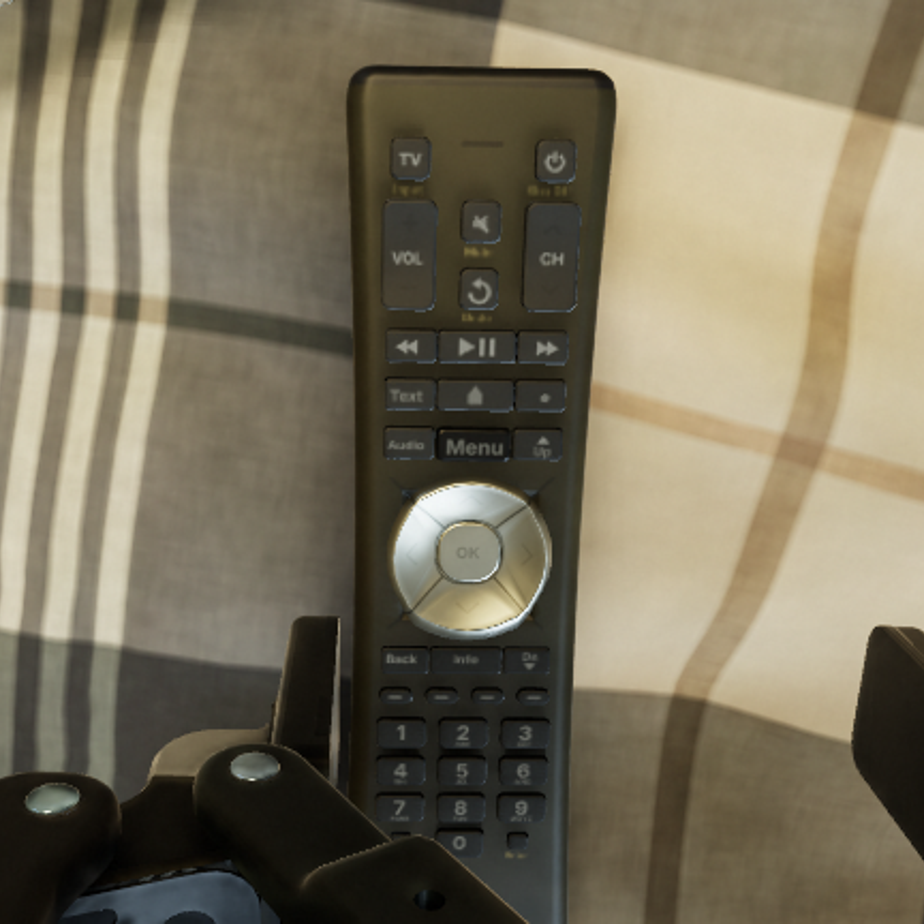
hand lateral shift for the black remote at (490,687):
left by 0.8 cm
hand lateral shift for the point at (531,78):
left by 0.3 cm
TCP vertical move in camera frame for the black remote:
down
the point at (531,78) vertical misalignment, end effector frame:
up by 8.1 cm
